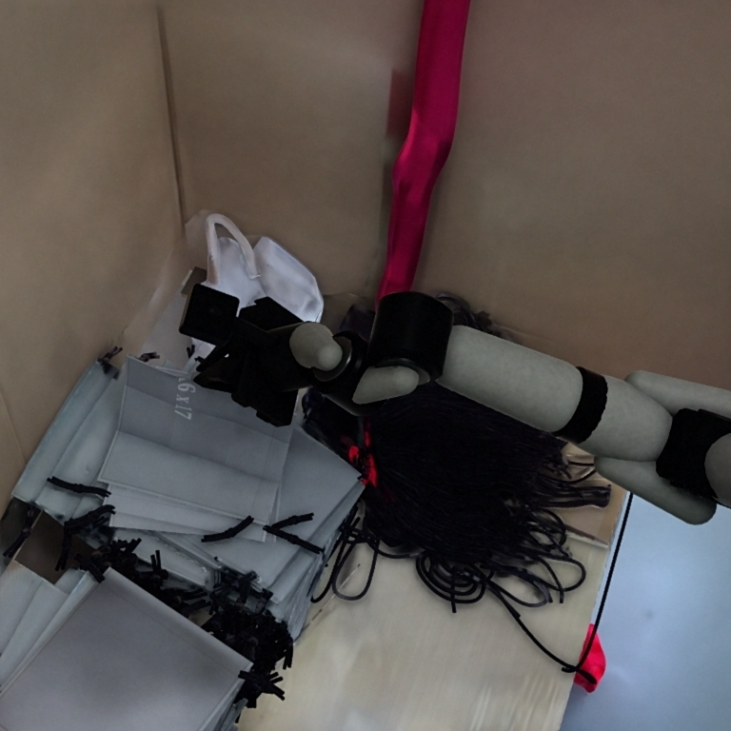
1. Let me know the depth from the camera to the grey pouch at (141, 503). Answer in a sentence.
The distance between the lens and the grey pouch at (141, 503) is 1.36 m.
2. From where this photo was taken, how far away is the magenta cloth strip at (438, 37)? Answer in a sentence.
Seen from the camera, the magenta cloth strip at (438, 37) lies at a depth of 1.19 m.
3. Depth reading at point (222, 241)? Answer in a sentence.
In this image, the depth of point (222, 241) is roughly 1.55 m.
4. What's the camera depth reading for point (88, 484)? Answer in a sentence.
The estimated depth of point (88, 484) from the camera is 1.39 m.
